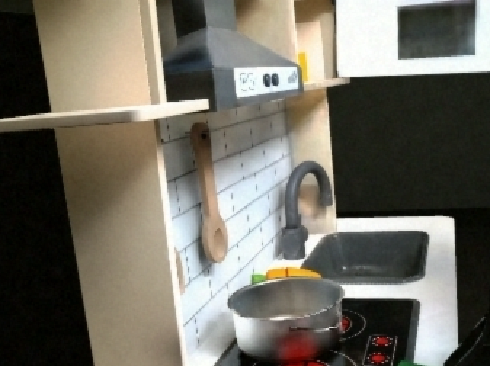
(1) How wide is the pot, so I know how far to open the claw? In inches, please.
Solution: 4.3 inches
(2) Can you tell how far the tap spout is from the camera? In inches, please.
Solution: 35.2 inches
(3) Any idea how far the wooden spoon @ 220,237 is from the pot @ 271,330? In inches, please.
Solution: 5.4 inches
